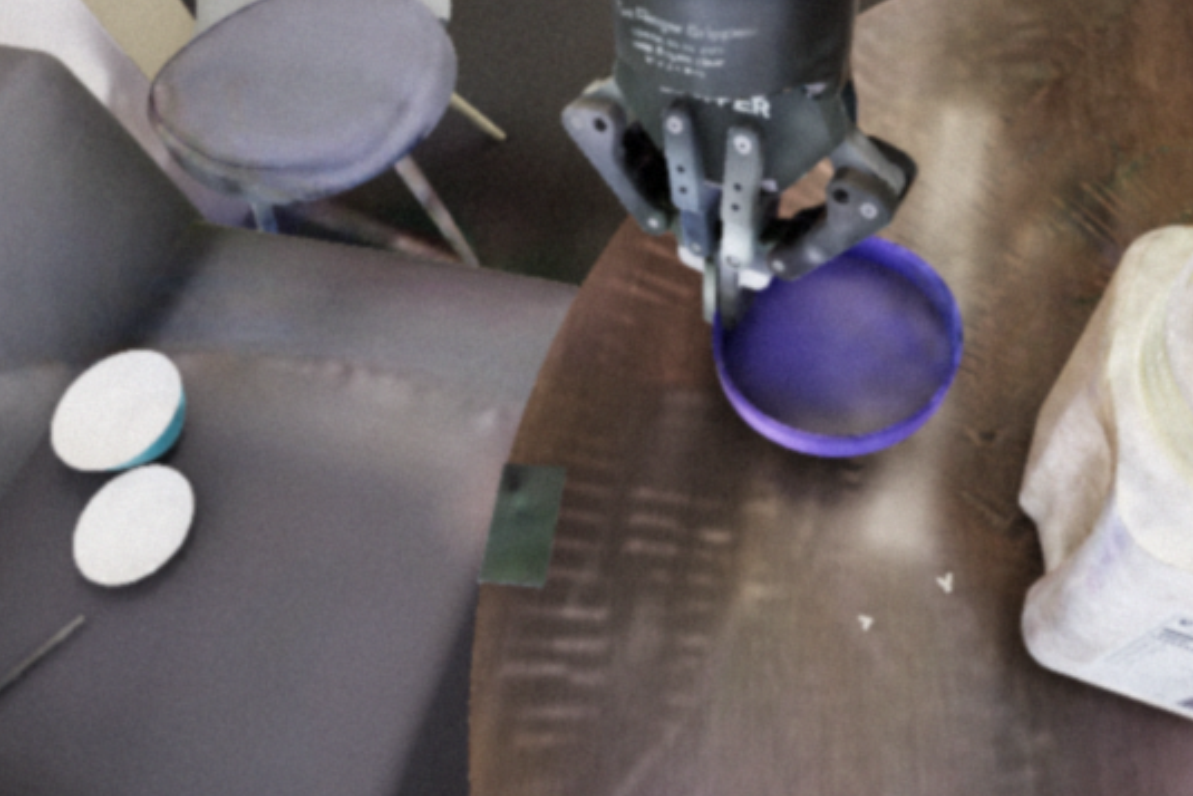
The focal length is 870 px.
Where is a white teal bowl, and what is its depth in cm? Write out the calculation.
Position in the image: (130, 406)
Edge pixels: (51, 431), (182, 393)
Size in pixels = sqrt((182 - 51)^2 + (431 - 393)^2) = 136 px
Physical size: about 18.4 cm
Distance from the camera = focal length * physical size / size in pixels = 870 * 18.4 / 136 = 117.7 cm
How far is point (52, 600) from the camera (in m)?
1.097
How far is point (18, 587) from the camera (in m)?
1.113
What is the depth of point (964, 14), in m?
0.466
